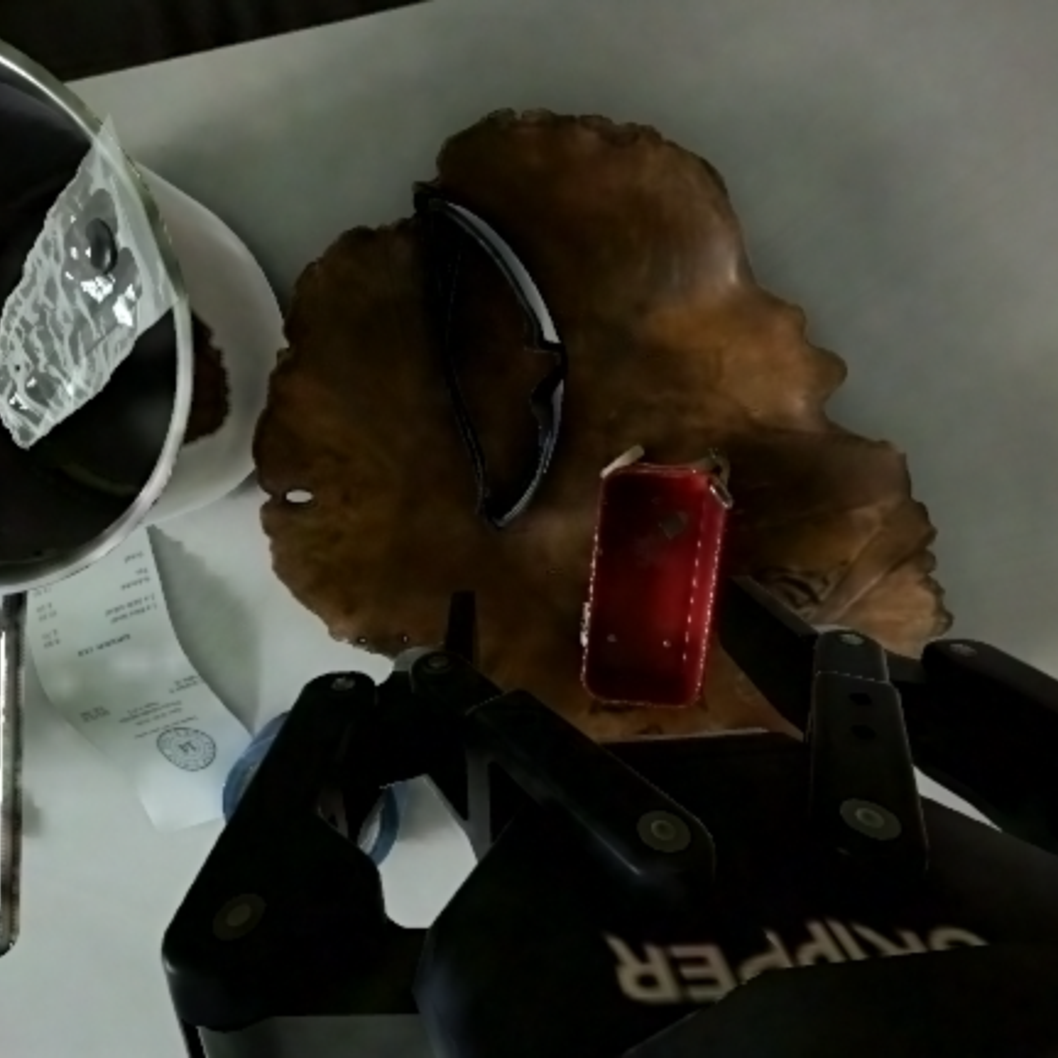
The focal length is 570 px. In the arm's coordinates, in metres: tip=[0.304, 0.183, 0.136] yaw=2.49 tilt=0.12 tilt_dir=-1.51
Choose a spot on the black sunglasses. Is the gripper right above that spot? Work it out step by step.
Black sunglasses: pixel (537, 309)
Going straight down, the gripper lands at: (566, 526)
Error right in the image ≈ -0.013 m
Error up in the image ≈ 0.093 m
Image right, in the arm's axes = (cos(yaw), sin(yaw)) = (cos(2.49), sin(2.49)) = (-0.795, 0.606)
Image up, in the arm's axes = (-sin(yaw), cos(yaw)) = (-0.606, -0.795)
Move = error right × image right + error up × image up = -0.013 × (-0.795, 0.606) + 0.093 × (-0.606, -0.795) = (-0.046, -0.082) m
Target = tip + move = (0.304, 0.183) + (-0.046, -0.082) = (0.258, 0.101) m
Distance to move = √((-0.046)² + (-0.082)²) = 0.094 m
Lined up (within 0.02 m)? 0.094 ≥ 0.02, so no
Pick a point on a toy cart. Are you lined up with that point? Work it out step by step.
Toy cart: pixel (650, 633)
Going straight down, the gripper lands at: (566, 526)
Error right in the image ≈ 0.033 m
Error up in the image ≈ -0.042 m
Image right, in the arm's axes = (cos(yaw), sin(yaw)) = (cos(2.49), sin(2.49)) = (-0.795, 0.606)
Image up, in the arm's axes = (-sin(yaw), cos(yaw)) = (-0.606, -0.795)
Move = error right × image right + error up × image up = 0.033 × (-0.795, 0.606) + (-0.042) × (-0.606, -0.795) = (-0.001, 0.053) m
Target = tip + move = (0.304, 0.183) + (-0.001, 0.053) = (0.303, 0.236) m
Distance to move = √((-0.001)² + 0.053²) = 0.053 m
Lined up (within 0.02 m)? 0.053 ≥ 0.02, so no
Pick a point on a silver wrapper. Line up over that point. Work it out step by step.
Silver wrapper: pixel (126, 290)
Going straight down, the gripper lands at: (566, 526)
Error right in the image ≈ -0.133 m
Error up in the image ≈ 0.097 m
Image right, in the arm's axes = (cos(yaw), sin(yaw)) = (cos(2.49), sin(2.49)) = (-0.795, 0.606)
Image up, in the arm's axes = (-sin(yaw), cos(yaw)) = (-0.606, -0.795)
Move = error right × image right + error up × image up = -0.133 × (-0.795, 0.606) + 0.097 × (-0.606, -0.795) = (0.047, -0.158) m
Target = tip + move = (0.304, 0.183) + (0.047, -0.158) = (0.351, 0.025) m
Distance to move = √(0.047² + (-0.158)²) = 0.165 m
Lined up to begin with (within 0.02 m)? 0.165 ≥ 0.02, so no
